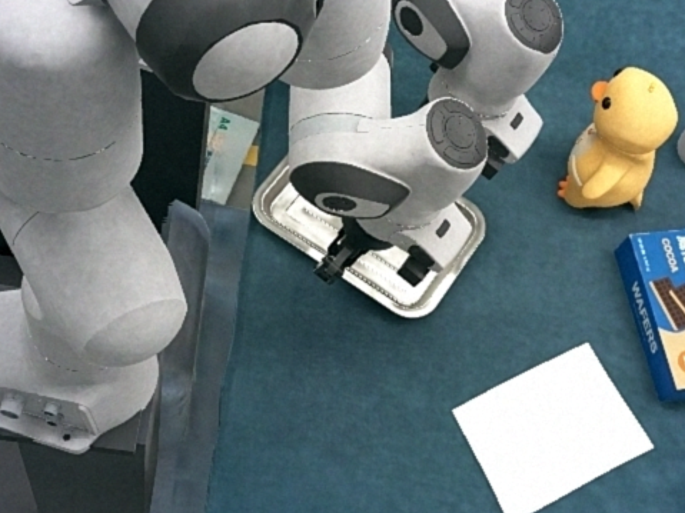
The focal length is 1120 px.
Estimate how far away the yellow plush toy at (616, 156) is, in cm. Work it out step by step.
Real size ≈ 18.5 cm
Opposite edges: (599, 206), (646, 71)
Apparent size = √((646 - 599)² + (206 - 71)²) = 143 px
Depth = focal length × real size / apparent size = 1120 × 18.5 / 143 = 144.9 cm
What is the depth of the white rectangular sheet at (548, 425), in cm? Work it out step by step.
Real size ≈ 14.7 cm
Opposite edges: (521, 374), (581, 485)
Apparent size = √((581 - 521)² + (485 - 374)²) = 126 px
Depth = focal length × real size / apparent size = 1120 × 14.7 / 126 = 130.7 cm
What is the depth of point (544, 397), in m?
1.333
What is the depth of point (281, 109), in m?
1.434
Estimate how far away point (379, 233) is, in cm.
114.2
